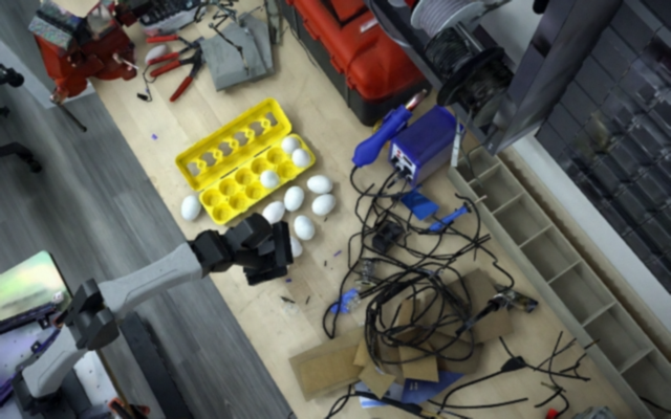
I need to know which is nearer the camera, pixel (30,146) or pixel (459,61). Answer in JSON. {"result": "pixel (459,61)"}
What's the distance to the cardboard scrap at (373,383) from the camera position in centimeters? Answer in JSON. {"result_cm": 135}
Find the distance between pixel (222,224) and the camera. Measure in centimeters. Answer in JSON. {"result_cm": 153}
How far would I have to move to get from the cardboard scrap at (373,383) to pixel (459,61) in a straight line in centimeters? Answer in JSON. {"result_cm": 69}
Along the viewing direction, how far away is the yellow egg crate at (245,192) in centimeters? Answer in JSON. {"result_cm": 153}
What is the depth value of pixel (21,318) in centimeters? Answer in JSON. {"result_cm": 146}
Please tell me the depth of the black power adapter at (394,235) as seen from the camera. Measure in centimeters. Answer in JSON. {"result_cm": 147}
